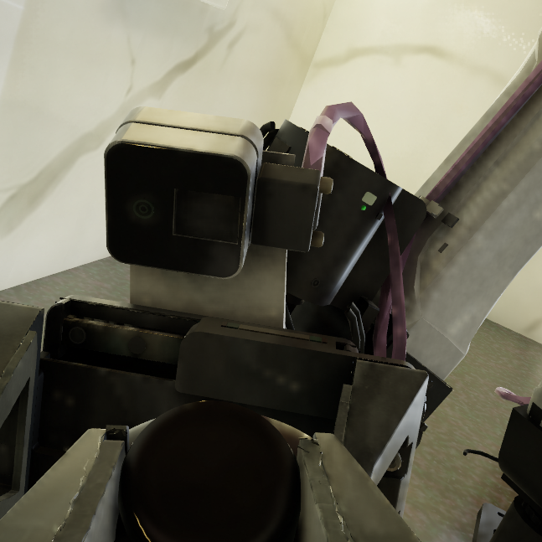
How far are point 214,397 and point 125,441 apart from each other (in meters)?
0.136

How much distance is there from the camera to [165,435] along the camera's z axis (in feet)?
0.301

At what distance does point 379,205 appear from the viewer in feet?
1.002

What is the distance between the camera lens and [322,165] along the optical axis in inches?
9.47

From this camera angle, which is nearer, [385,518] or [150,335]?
[385,518]

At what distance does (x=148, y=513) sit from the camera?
3.36 inches

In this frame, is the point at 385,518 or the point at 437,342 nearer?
the point at 385,518

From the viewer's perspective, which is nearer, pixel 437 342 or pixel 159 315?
pixel 159 315

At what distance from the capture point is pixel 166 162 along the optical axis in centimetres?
20.4

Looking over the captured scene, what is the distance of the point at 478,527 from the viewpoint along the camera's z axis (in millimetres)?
623

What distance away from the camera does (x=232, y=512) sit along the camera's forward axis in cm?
8.7

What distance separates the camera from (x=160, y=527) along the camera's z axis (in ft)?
0.277

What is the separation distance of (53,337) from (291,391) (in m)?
0.079

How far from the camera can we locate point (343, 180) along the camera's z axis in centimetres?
29.4

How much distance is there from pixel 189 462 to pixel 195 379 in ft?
0.462

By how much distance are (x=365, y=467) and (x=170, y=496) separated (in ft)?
0.349

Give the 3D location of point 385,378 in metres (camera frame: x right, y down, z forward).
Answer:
(0.032, 0.030, 0.216)

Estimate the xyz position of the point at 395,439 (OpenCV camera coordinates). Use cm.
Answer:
(3.2, 4.3, 20.0)

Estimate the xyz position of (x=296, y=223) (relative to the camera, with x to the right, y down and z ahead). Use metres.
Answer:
(0.007, -0.014, 0.217)

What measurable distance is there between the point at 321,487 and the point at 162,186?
0.140 m

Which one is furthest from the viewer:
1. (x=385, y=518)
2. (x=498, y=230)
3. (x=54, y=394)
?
(x=498, y=230)

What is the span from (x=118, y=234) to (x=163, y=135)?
3.3cm

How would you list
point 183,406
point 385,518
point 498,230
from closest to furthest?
point 385,518
point 183,406
point 498,230
